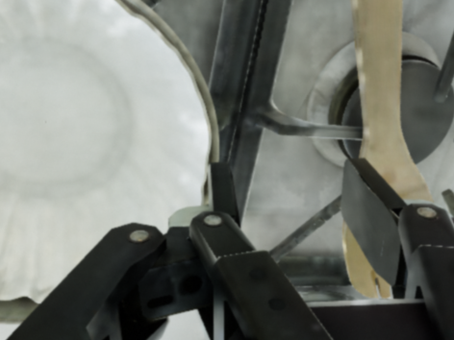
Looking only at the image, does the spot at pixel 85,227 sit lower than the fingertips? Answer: Yes
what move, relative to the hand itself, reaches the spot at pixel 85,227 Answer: Left 8.7 cm, down 5.5 cm, forward 6.9 cm
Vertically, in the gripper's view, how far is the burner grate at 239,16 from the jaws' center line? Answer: Up 4.3 cm
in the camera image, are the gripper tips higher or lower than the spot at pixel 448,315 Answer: Higher
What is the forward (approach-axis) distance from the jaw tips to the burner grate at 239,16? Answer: Around 12.0 cm
